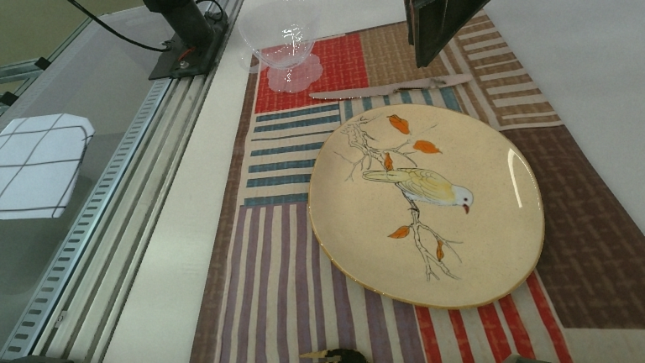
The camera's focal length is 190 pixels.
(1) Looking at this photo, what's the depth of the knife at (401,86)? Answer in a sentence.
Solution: In this image, the depth of the knife at (401,86) is roughly 26.7 cm.
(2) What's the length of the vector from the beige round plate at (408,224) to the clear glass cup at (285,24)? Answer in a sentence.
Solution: A straight line from the beige round plate at (408,224) to the clear glass cup at (285,24) would be 33.4 cm long.
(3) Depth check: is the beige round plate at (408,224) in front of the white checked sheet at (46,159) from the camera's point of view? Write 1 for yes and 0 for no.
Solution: 1
